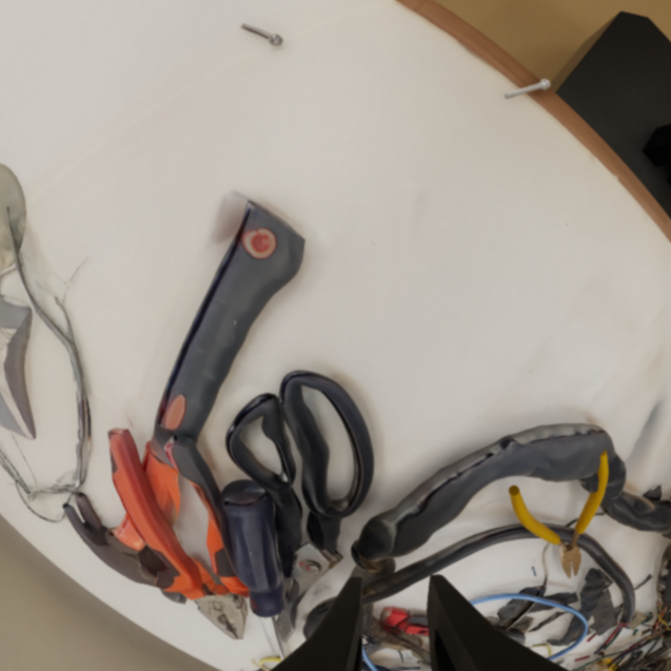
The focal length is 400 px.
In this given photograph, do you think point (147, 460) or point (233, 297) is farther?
point (147, 460)

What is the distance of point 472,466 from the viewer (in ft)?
0.594

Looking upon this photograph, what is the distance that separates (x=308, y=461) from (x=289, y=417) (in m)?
0.026

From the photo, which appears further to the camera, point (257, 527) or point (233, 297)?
point (257, 527)

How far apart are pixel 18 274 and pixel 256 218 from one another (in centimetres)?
17.6

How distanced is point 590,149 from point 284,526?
26.5 cm

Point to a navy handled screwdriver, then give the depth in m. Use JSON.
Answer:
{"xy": [250, 552], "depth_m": 0.198}

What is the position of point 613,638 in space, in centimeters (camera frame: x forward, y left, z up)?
(24.4, -26.2, -30.9)

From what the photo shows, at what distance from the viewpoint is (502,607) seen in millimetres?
235

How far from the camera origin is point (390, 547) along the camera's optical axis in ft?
0.623

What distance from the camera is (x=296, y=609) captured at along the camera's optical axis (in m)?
0.241

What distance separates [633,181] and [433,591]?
0.695ft

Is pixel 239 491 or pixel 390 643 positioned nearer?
pixel 239 491

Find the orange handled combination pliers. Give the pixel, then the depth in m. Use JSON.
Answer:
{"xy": [231, 600], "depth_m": 0.237}

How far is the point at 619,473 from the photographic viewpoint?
175 millimetres

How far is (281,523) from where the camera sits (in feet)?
0.695

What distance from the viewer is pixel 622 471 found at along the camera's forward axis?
0.575ft

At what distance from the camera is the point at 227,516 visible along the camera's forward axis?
0.194 metres

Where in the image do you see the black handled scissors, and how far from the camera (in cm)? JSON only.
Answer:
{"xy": [275, 413], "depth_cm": 19.4}

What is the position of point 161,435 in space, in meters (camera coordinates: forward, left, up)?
(0.198, 0.094, -0.054)
